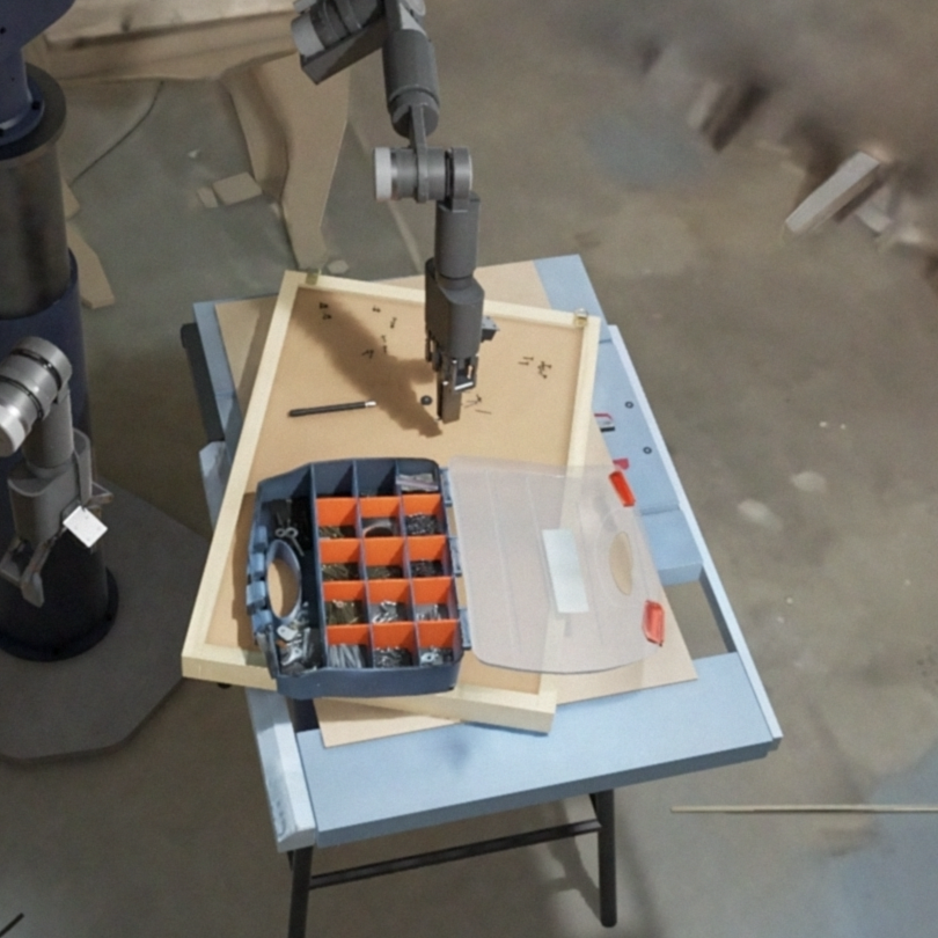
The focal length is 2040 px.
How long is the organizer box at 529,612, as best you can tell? The estimated length of the organizer box at 529,612 is 0.46m.
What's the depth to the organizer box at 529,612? The camera is separated from the organizer box at 529,612 by 2.26m.
